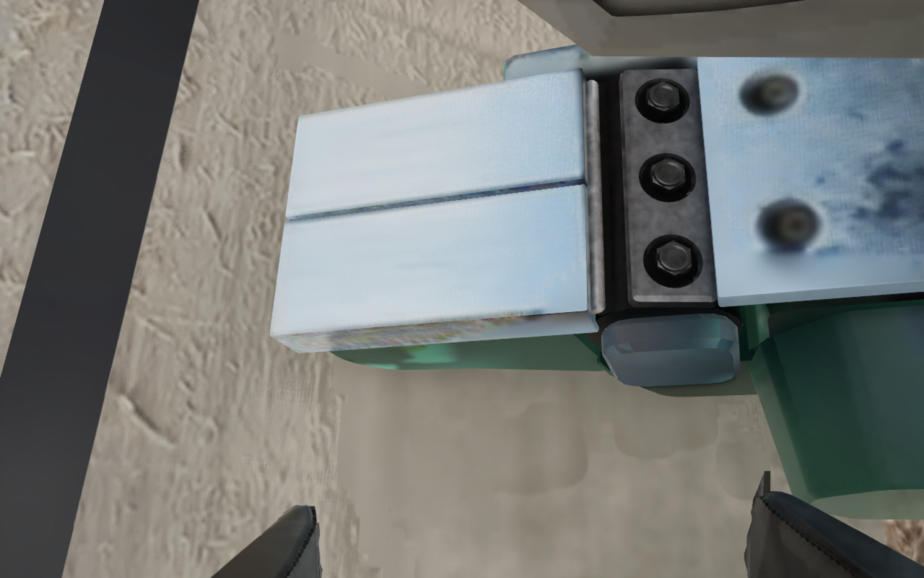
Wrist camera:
### Please estimate how far the spot at (875,384) lies ahead of the gripper tips along its pointing axis. (Unit: cm) Digits only.
8.1

### Ignoring left-right and up-down, how far ahead of the fingers along the approach axis is the spot at (847,501) in cm? Digits only.
8.3

### Which horizontal and vertical shift centers the end effector on the spot at (642,171) in cm?
right by 3.8, up by 1.5

### hmm, the spot at (875,384)... left of my hand or right?
right

### Should the jaws be shifted right to match up with the spot at (847,501)? Yes or no?
yes

### Give me the depth of the spot at (642,171). (Unit: cm) Digits only.
21.6

